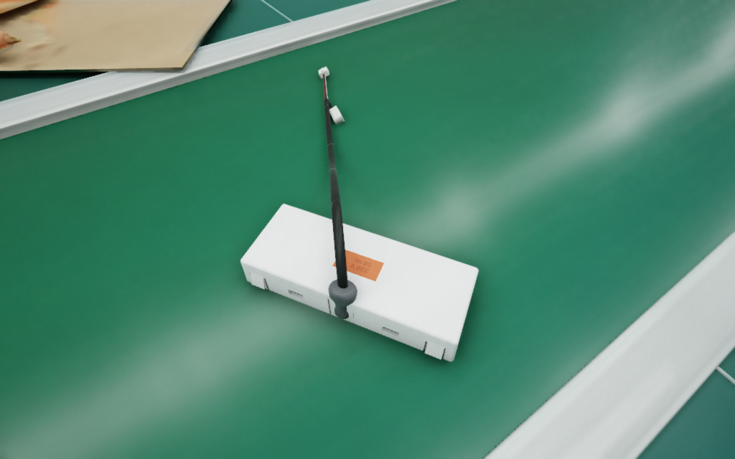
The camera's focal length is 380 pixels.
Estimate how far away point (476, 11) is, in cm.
49.4
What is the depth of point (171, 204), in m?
0.282
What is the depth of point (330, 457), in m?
0.182
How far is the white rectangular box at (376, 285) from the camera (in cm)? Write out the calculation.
Actual size ≈ 12.9 cm
Endpoints: (251, 244), (465, 315)
Apparent size = √((465 − 251)² + (315 − 244)²) = 225 px
Depth = focal length × actual size ÷ apparent size = 380 × 12.9 ÷ 225 = 21.8 cm
